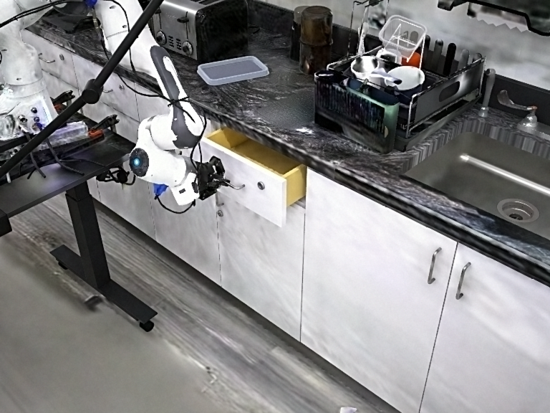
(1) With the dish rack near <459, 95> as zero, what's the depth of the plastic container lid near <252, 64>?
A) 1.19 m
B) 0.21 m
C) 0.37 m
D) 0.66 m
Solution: C
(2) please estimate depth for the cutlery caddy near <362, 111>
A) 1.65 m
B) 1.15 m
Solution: A
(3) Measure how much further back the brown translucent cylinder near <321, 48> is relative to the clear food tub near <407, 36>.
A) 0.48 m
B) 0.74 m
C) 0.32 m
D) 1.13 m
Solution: C
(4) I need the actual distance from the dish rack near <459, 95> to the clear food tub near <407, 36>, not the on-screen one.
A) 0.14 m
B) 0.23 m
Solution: B
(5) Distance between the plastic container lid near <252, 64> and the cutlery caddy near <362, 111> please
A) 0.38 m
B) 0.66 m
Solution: B
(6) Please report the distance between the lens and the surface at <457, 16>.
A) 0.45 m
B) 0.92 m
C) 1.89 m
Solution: C
